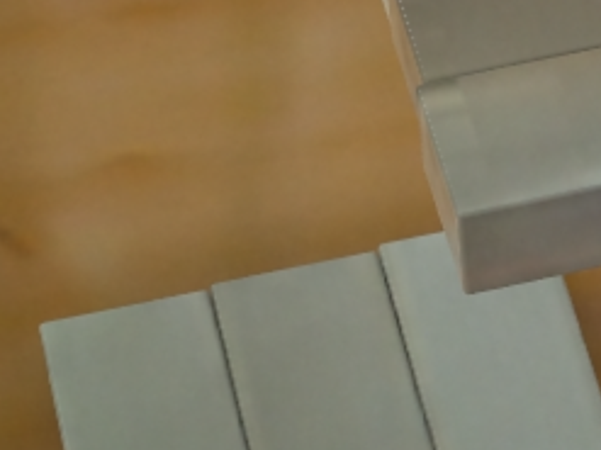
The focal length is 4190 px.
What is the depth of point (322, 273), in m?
0.59
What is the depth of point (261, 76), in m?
0.64
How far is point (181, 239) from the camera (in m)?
0.62
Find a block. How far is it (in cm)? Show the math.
Location: (154, 383)
Endpoints: (61, 440), (235, 404)
Span in the image = sqrt((235 - 61)**2 + (440 - 404)**2) = 178 px
Actual span ~ 2.4 cm
Distance from the camera = focal length * actual span / span in the image = 4190 * 2.4 / 178 = 56.5 cm
